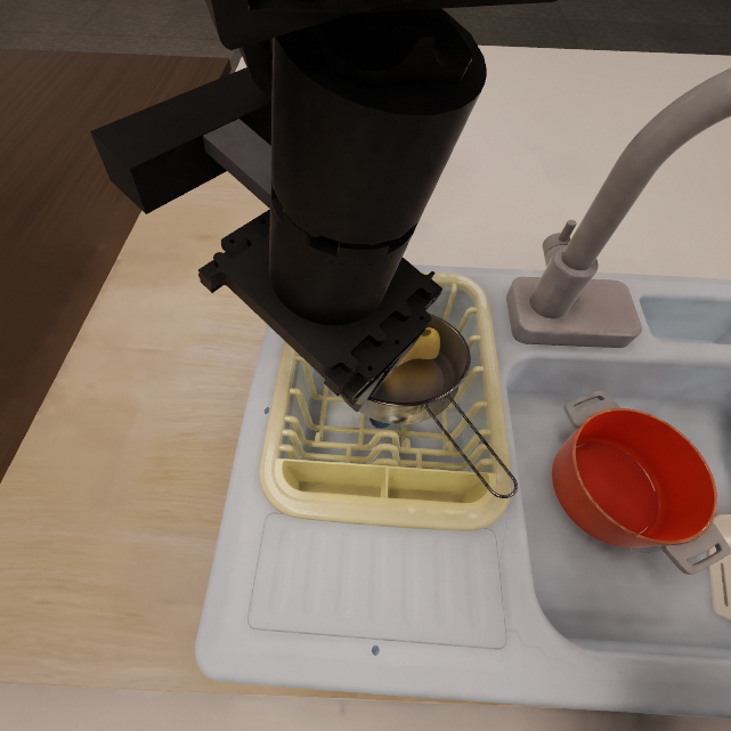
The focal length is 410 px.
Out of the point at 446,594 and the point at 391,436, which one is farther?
the point at 391,436

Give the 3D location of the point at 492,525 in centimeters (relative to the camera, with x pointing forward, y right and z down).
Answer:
(23.5, 7.1, 9.0)

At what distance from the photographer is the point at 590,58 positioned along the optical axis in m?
0.757

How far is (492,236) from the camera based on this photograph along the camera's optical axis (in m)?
0.504

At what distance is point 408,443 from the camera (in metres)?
0.298

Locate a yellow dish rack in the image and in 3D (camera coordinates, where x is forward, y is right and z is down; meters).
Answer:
(292, 496), at (0.234, -0.042, 0.075)

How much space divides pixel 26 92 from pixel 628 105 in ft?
3.321

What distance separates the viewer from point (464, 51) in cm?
10.4

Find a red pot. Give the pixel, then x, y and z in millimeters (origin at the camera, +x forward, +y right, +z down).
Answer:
[674, 505], at (293, 213, 97)

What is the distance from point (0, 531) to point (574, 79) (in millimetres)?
979

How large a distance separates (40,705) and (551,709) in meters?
0.331

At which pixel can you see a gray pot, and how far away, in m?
(420,391), 0.304 m

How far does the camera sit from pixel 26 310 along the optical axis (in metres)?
0.449

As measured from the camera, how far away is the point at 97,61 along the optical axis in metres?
0.749

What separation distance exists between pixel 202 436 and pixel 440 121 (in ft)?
1.045

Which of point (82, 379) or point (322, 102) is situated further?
point (82, 379)

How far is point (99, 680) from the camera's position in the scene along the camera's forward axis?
264 millimetres

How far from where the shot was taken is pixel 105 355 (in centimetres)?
38.8

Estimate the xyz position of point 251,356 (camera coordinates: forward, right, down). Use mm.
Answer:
(392, -110, -8)

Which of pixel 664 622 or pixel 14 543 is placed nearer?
pixel 664 622
